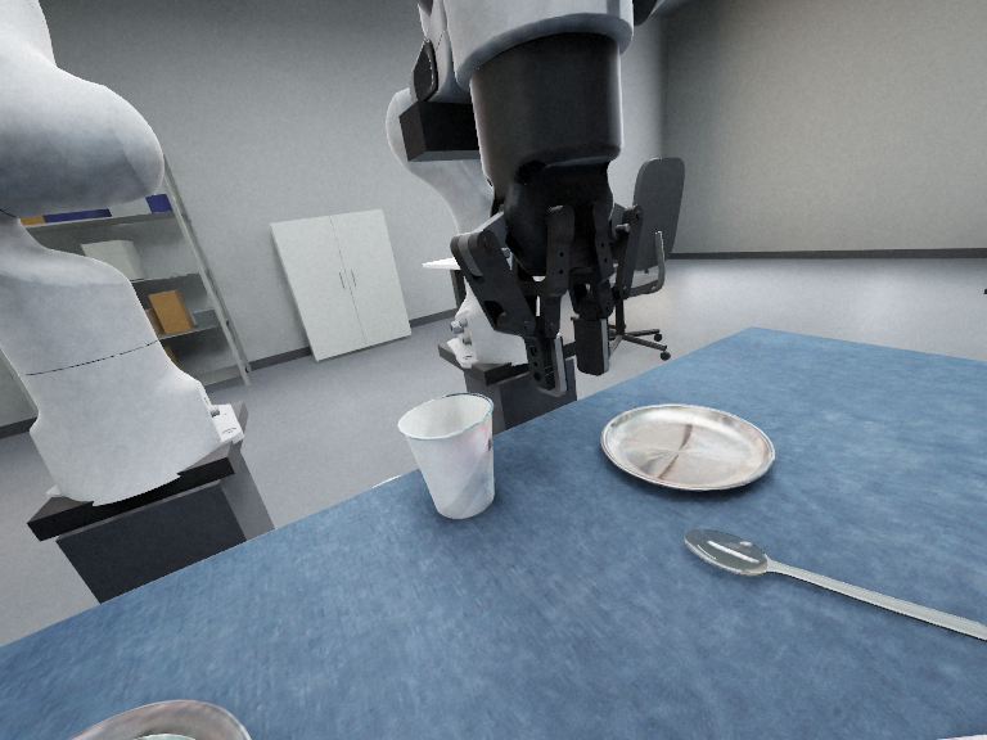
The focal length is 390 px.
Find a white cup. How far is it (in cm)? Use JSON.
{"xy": [436, 445], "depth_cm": 28.5}
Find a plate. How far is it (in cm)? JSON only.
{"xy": [686, 438], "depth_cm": 37.4}
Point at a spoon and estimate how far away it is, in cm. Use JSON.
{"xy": [724, 547], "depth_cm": 25.3}
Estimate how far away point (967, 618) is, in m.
0.20
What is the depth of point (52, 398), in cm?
37.0
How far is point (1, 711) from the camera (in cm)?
22.8
